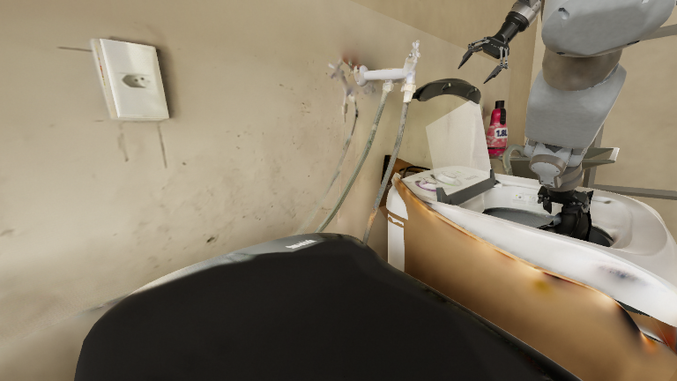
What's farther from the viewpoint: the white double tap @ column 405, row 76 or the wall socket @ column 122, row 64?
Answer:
In terms of distance to the camera, between the white double tap @ column 405, row 76 and the wall socket @ column 122, row 64 the larger belongs to the white double tap.
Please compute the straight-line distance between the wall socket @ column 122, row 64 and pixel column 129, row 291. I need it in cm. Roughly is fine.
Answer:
Taking depth into account, the wall socket @ column 122, row 64 and pixel column 129, row 291 are 39 cm apart.
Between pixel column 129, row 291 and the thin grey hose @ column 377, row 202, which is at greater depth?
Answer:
Between the thin grey hose @ column 377, row 202 and pixel column 129, row 291, the one that lies farther from the camera is the thin grey hose @ column 377, row 202.
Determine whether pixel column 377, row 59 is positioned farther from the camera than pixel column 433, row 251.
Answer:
yes
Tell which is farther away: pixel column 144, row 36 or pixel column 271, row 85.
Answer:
Of the pair pixel column 144, row 36 and pixel column 271, row 85, the one farther out is pixel column 271, row 85.
